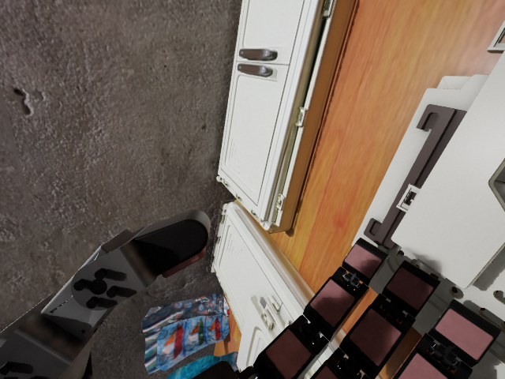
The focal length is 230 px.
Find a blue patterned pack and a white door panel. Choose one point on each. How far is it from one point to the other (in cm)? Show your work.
Blue patterned pack: pixel (171, 343), depth ≈ 56.0 cm
White door panel: pixel (271, 33), depth ≈ 32.0 cm
Difference across the image ≈ 62.9 cm
Depth difference = 56.0 - 32.0 = 24.0 cm
Distance = √(difference across the image² + depth difference²) = √(62.9² + 24.0²) = 67.3 cm
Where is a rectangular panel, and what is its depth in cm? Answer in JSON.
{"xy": [314, 104], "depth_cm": 29.4}
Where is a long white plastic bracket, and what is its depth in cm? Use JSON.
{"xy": [467, 218], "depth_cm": 15.5}
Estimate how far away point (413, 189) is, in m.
0.191
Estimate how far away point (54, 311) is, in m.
0.092
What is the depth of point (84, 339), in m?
0.094
